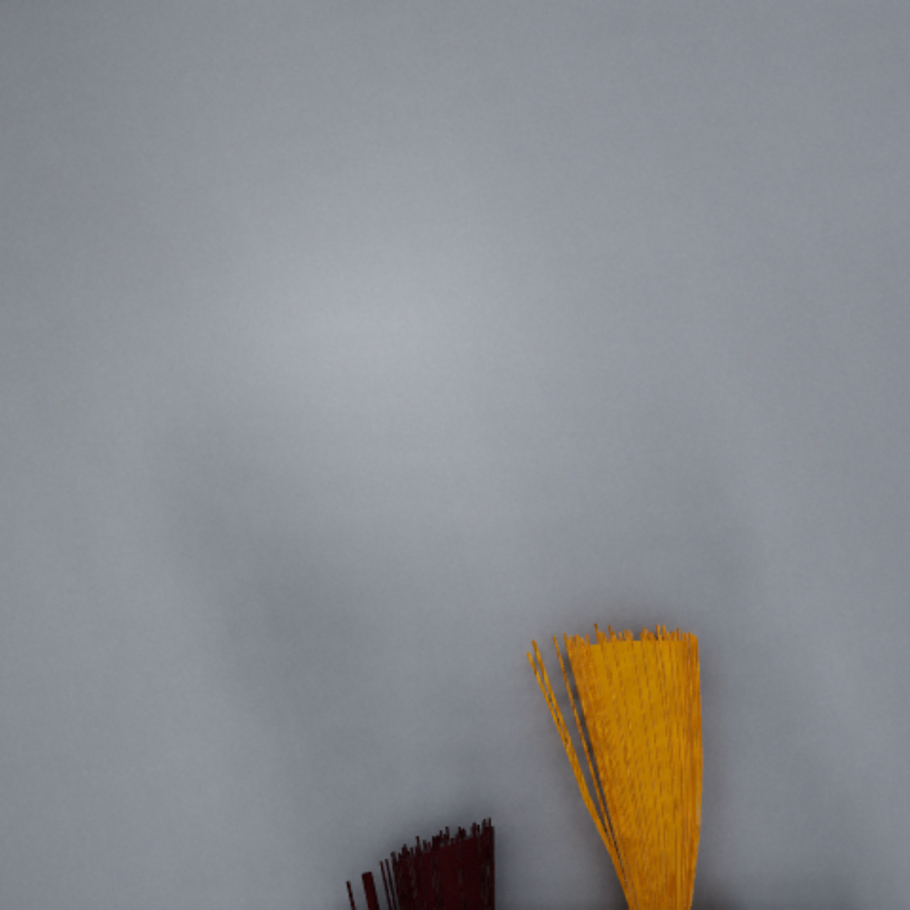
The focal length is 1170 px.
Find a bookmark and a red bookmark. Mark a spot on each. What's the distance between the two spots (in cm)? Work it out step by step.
Bookmark: at (643, 734), depth ≈ 21.6 cm
Red bookmark: at (467, 867), depth ≈ 21.1 cm
Gap in the image plane ≈ 3.9 cm
Depth gap = 21.6 - 21.1 = 0.5 cm
Total distance = √(gap in the image plane² + depth gap²) = √(3.9² + 0.5²) = 3.9 cm
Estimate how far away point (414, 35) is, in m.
0.243
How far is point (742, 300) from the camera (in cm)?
23.9
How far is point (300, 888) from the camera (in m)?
0.213
